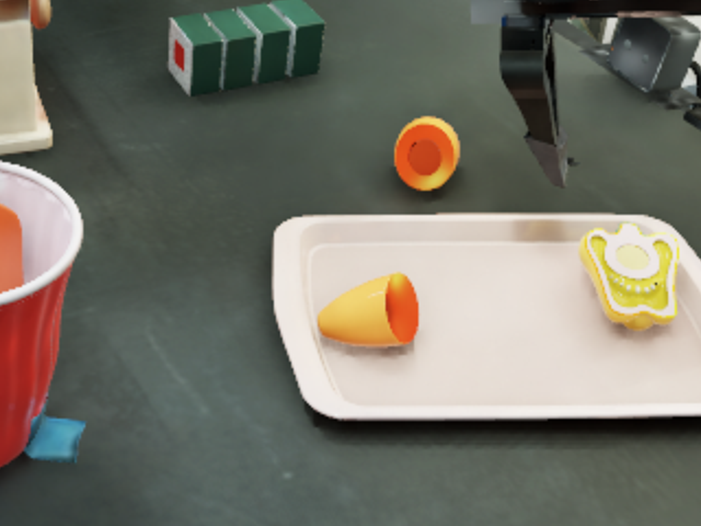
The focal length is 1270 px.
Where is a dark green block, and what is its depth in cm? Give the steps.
Position in the image: (204, 64)
Edges: (196, 13), (196, 95)
Size in pixels = 95 - 13 = 82 px
Actual size ≈ 5.3 cm
Distance from the camera = focal length × actual size / size in pixels = 1270 × 5.3 / 82 = 82.1 cm
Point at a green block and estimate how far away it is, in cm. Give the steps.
Position in the image: (244, 38)
Edges: (226, 9), (243, 87)
Size in pixels = √((243 - 226)² + (87 - 9)²) = 80 px
Actual size ≈ 5.1 cm
Distance from the camera = focal length × actual size / size in pixels = 1270 × 5.1 / 80 = 81.0 cm
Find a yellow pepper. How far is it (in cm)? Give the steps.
Position in the image: (616, 275)
Edges: (591, 276), (674, 276)
Size in pixels = 674 - 591 = 83 px
Actual size ≈ 4.0 cm
Distance from the camera = focal length × actual size / size in pixels = 1270 × 4.0 / 83 = 61.2 cm
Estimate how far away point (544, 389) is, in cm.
59.0
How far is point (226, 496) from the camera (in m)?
0.537
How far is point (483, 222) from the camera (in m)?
0.679
